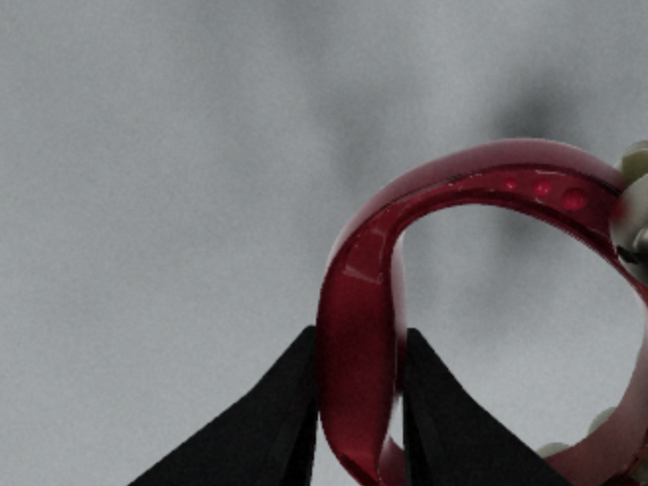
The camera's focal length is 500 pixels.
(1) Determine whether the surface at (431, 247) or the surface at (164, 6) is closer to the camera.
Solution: the surface at (164, 6)
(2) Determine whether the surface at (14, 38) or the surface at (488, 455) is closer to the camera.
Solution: the surface at (488, 455)
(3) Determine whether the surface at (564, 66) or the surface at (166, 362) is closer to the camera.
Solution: the surface at (564, 66)
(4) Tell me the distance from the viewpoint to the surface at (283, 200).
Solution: about 0.154m
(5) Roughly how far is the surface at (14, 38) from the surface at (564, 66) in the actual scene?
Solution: about 0.146m
